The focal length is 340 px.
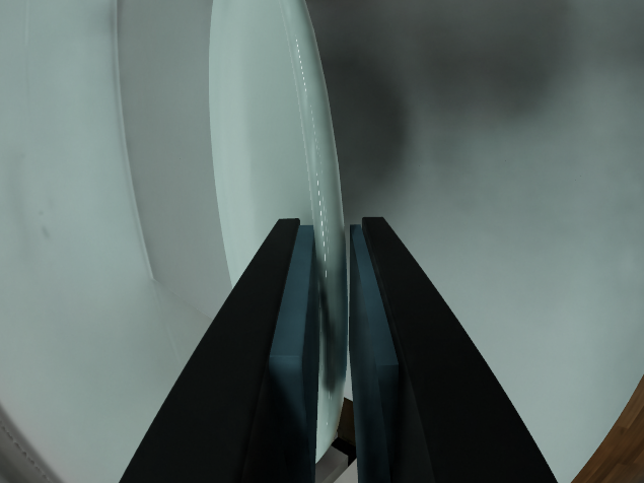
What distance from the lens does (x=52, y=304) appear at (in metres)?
0.641

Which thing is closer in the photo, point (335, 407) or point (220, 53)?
point (335, 407)

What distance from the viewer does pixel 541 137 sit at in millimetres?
203

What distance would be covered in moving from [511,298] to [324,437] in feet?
0.817

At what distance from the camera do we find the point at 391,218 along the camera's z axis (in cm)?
31.4

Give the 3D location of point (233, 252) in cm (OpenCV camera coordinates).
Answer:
(-6.9, 0.8, 25.5)

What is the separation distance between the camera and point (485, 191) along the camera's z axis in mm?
246

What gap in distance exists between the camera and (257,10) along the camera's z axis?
85 mm

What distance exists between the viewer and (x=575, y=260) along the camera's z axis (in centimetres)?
20.9

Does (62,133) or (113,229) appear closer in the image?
(62,133)

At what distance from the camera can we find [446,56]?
22.9 centimetres

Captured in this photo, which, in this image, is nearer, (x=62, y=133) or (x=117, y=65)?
(x=62, y=133)

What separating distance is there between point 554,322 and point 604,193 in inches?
4.54

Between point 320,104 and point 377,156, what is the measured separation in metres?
0.269

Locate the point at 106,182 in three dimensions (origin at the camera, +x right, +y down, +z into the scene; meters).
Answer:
(-0.541, -0.155, 0.717)

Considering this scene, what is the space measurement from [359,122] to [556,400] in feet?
1.083

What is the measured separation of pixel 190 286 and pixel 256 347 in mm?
726

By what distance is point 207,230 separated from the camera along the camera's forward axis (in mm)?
558

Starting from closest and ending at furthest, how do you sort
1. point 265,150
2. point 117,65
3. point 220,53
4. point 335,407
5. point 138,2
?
point 335,407 < point 265,150 < point 220,53 < point 138,2 < point 117,65

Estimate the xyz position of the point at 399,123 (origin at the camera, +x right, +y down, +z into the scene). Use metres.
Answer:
(0.068, -0.104, 0.278)

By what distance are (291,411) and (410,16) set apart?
301mm

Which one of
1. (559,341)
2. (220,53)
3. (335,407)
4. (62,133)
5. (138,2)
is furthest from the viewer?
(62,133)

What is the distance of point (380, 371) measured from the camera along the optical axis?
0.027 metres
